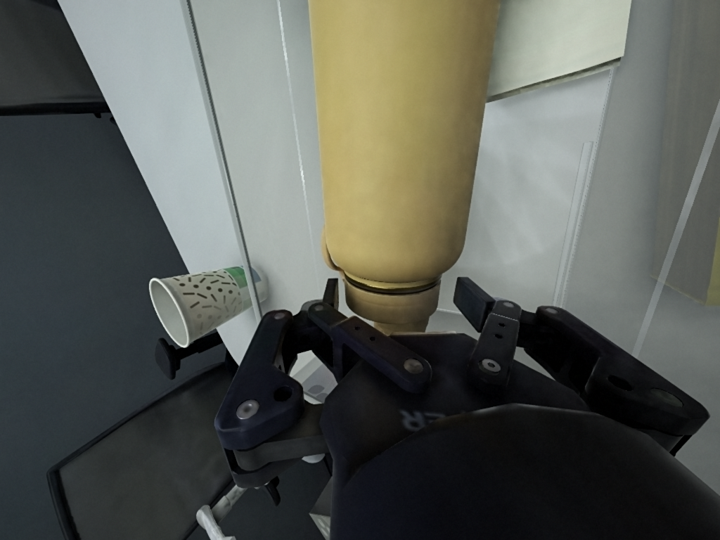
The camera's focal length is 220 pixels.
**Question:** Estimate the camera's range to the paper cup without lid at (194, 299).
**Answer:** 24.5 cm

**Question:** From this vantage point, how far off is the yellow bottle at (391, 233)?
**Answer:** 10.6 cm

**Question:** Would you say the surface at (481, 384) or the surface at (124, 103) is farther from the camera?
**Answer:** The surface at (124, 103)

